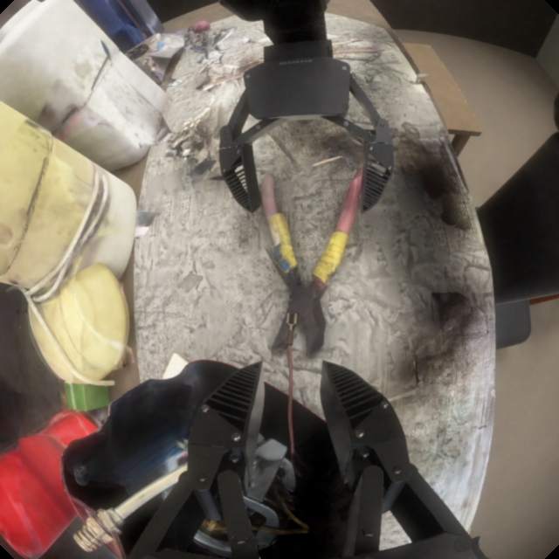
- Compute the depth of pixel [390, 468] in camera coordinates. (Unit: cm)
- 6.9 centimeters
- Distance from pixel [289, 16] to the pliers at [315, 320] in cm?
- 24.9 centimeters
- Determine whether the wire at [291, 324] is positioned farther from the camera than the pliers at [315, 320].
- no
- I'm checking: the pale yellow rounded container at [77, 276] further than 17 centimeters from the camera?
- yes
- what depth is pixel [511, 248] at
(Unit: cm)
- 28.1 centimeters
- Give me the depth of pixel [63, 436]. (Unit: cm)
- 21.5 centimeters
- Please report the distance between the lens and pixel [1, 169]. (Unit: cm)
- 12.5 centimeters
